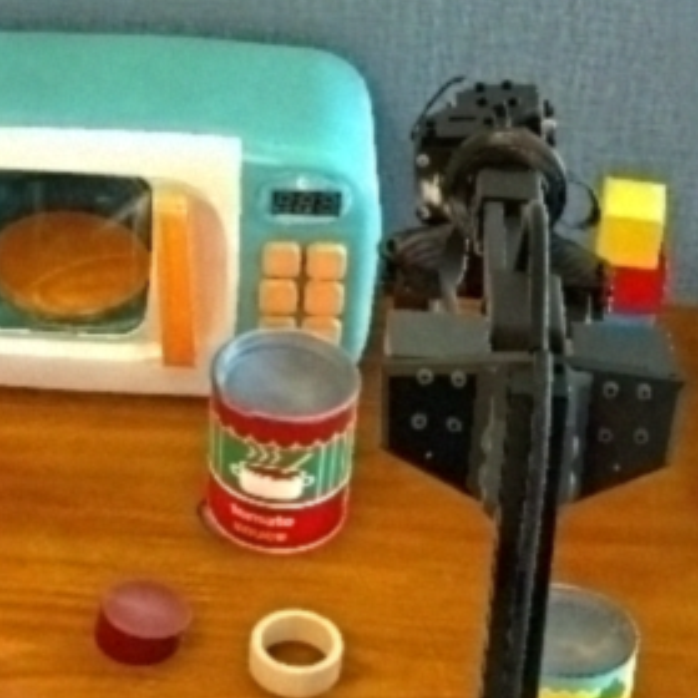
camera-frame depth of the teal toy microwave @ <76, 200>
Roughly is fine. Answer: The teal toy microwave @ <76, 200> sits about 2.0m away.
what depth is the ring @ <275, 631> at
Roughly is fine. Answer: The ring @ <275, 631> sits about 2.0m away.
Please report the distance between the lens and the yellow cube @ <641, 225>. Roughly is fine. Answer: Roughly 2.0m from the viewpoint.
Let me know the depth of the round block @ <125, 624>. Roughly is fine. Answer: Maybe 1.9m.
